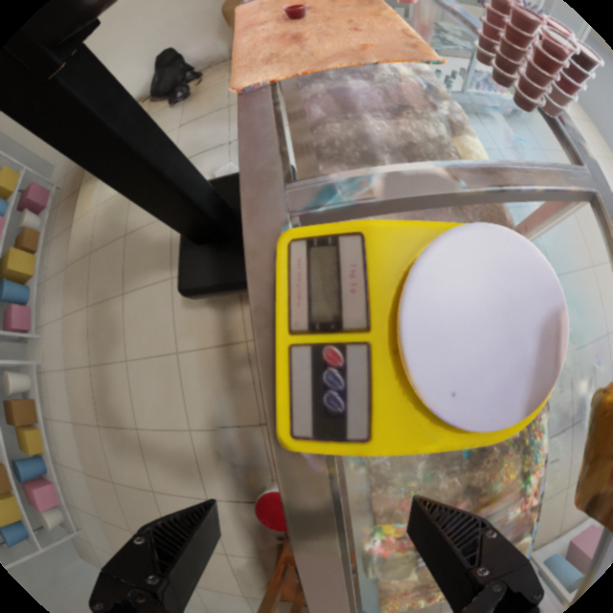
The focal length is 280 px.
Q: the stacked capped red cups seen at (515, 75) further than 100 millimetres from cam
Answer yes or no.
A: yes
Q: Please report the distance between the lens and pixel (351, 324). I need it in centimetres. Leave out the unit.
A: 18.0
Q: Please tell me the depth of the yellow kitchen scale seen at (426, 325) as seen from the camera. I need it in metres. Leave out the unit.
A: 0.158
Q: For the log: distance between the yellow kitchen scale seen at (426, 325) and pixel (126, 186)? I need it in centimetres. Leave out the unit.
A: 82.3
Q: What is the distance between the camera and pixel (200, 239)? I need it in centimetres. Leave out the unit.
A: 106.4
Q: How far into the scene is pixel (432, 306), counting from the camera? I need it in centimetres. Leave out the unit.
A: 15.9
